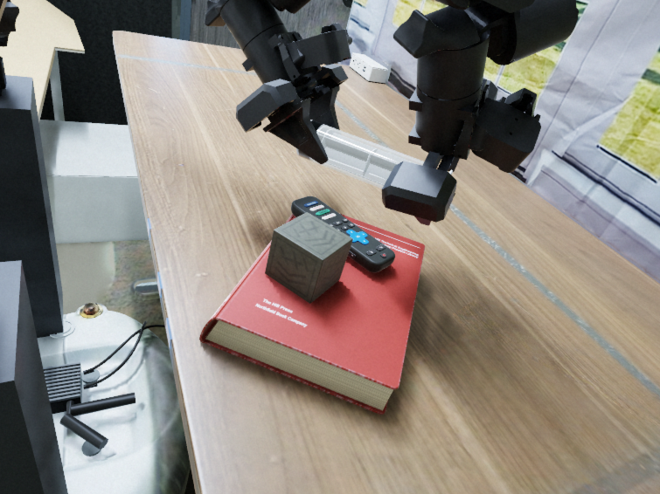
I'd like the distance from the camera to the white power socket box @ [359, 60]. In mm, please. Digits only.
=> 1314
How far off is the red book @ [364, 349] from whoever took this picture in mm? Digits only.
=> 374
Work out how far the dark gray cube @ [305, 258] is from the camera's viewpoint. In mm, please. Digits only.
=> 384
